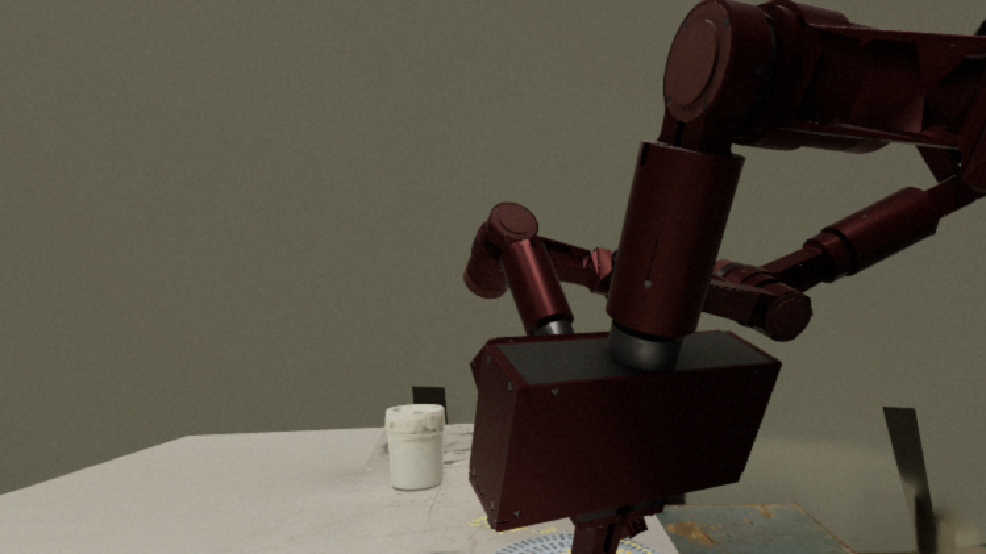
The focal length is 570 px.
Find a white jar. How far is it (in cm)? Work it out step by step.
Position in the image: (424, 450)
Edges: (415, 431), (418, 490)
Span in the image = sqrt((418 - 415)**2 + (490 - 431)**2) = 59 px
Physical span ~ 6.6 cm
Distance from the camera = focal length * physical span / span in the image = 570 * 6.6 / 59 = 63.8 cm
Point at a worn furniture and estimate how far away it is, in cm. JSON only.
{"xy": [712, 546], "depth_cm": 98.8}
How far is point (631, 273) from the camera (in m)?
0.267
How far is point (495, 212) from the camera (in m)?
0.564
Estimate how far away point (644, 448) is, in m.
0.299
